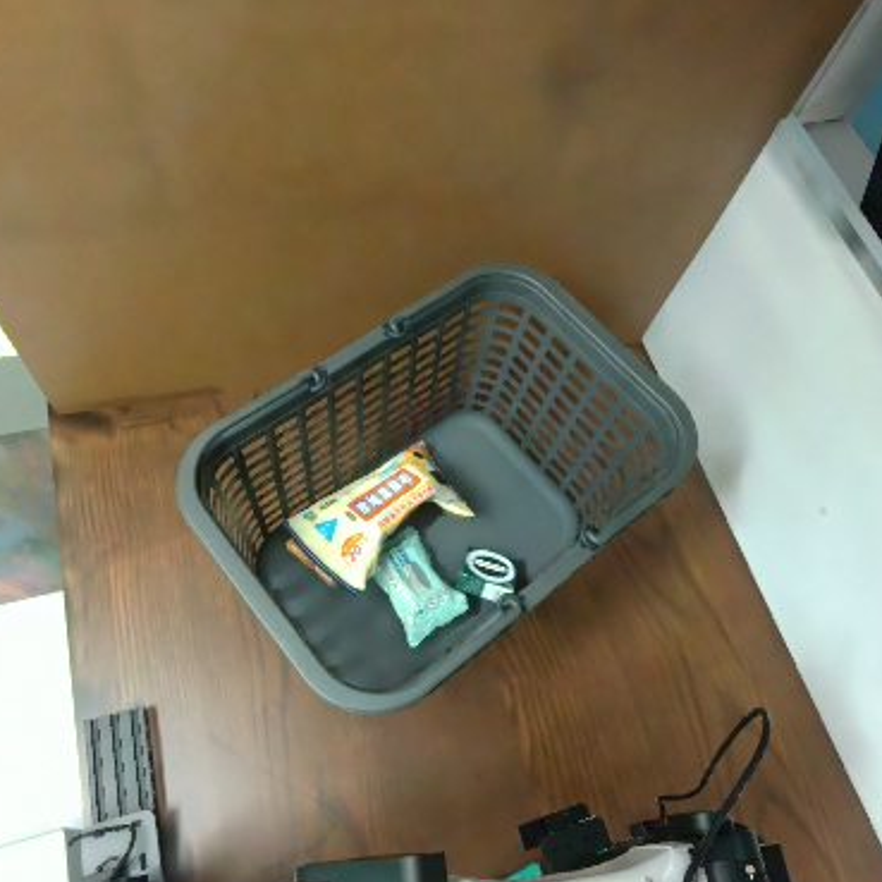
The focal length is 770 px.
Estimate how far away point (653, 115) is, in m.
0.739
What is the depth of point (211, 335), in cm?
90.5
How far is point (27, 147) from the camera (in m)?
0.632
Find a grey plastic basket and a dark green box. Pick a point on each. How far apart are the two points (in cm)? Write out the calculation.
Grey plastic basket: pixel (357, 651), depth: about 85.1 cm
Dark green box: pixel (481, 574), depth: about 85.4 cm
Offset across the image: about 16.2 cm
Depth offset = 85.4 - 85.1 = 0.3 cm
Straight-line distance = sqrt(offset across the image^2 + depth offset^2) = sqrt(16.2^2 + 0.3^2) = 16.2 cm
